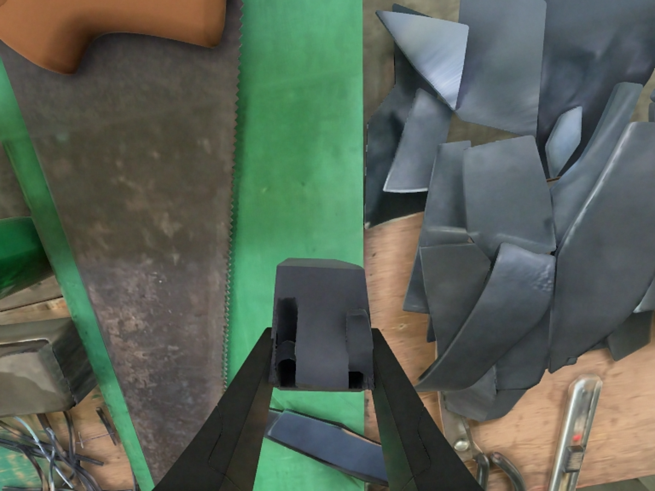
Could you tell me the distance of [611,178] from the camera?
0.420 feet

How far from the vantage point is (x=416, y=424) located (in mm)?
81

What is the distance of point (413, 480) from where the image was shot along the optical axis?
0.232 feet

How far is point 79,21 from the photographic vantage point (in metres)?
0.14

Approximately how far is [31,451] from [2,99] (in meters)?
0.31

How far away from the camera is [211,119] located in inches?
6.64

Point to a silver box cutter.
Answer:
(576,418)

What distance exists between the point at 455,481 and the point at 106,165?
0.23 metres

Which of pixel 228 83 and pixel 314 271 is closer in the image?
pixel 314 271

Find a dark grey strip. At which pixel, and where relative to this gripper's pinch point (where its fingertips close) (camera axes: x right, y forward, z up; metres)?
[507,314], offset (0.107, 0.040, -0.001)

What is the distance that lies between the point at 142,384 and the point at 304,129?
0.794 ft

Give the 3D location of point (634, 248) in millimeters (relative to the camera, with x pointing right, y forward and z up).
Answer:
(155, 140, -2)

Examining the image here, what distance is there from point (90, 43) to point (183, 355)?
213mm

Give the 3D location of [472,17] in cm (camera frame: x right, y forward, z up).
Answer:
(7.7, 14.7, 12.2)

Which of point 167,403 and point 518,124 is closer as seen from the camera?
point 518,124

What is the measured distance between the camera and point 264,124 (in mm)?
174

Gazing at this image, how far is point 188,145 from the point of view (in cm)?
17.3

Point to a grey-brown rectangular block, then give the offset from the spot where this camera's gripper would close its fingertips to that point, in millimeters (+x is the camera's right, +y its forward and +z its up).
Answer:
(75,364), offset (-192, 96, -54)

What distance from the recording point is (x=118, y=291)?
204 millimetres

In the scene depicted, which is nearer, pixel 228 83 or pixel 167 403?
pixel 228 83
